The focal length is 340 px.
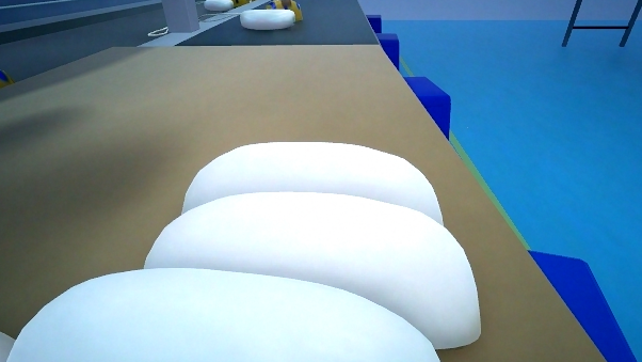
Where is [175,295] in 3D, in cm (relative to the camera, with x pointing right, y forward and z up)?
(-2.6, 6.1, -2.0)

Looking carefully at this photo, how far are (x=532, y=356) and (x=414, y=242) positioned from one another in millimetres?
48

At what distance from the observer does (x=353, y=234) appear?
78 mm

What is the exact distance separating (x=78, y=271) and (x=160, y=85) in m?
0.22

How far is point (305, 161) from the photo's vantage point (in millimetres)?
105

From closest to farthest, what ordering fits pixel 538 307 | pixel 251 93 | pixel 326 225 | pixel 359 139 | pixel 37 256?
pixel 326 225 < pixel 538 307 < pixel 37 256 < pixel 359 139 < pixel 251 93

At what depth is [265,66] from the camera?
1.168 ft

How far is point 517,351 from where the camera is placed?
9.0 centimetres

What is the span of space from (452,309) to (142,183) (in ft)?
0.48

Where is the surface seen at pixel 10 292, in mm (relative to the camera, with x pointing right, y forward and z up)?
(-100, 111, -35)

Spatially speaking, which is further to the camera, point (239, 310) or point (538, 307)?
point (538, 307)

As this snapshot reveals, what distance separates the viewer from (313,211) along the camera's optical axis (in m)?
0.08

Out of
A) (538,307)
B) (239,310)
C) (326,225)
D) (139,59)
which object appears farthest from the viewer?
(139,59)

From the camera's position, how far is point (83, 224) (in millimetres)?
139

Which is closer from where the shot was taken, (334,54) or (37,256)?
(37,256)

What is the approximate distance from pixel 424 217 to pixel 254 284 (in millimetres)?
47

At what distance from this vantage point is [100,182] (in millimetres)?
166

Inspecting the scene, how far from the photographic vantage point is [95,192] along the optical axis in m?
0.16

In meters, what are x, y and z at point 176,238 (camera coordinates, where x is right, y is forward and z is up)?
(-0.036, 0.084, -0.014)

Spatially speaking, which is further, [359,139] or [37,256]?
[359,139]

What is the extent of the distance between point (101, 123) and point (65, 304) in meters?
0.20

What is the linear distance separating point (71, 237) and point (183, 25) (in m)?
0.52

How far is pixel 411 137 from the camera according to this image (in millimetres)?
205
